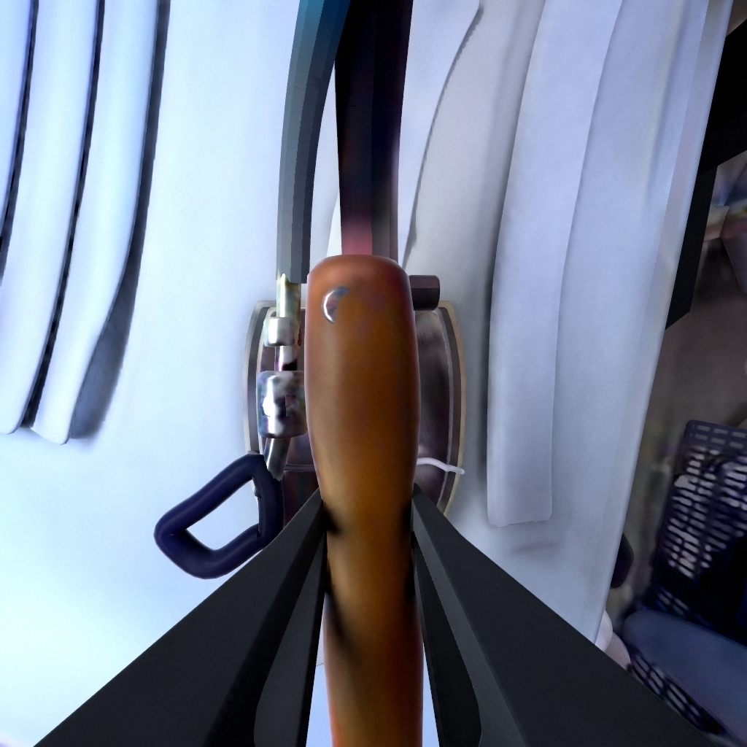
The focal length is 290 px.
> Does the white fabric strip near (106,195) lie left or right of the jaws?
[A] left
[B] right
[A]
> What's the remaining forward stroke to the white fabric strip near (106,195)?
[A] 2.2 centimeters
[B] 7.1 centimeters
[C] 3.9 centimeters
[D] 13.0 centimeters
[D]
